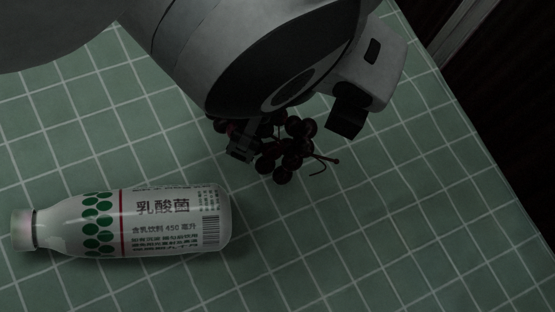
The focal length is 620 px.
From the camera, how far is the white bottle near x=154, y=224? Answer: approx. 23.0 inches
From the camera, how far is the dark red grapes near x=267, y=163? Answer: approx. 24.4 inches
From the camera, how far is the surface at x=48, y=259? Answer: approx. 24.2 inches
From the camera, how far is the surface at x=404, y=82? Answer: approx. 30.7 inches
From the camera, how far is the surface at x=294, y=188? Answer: approx. 27.4 inches
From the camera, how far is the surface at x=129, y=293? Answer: approx. 24.4 inches
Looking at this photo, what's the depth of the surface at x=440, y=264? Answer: approx. 27.5 inches
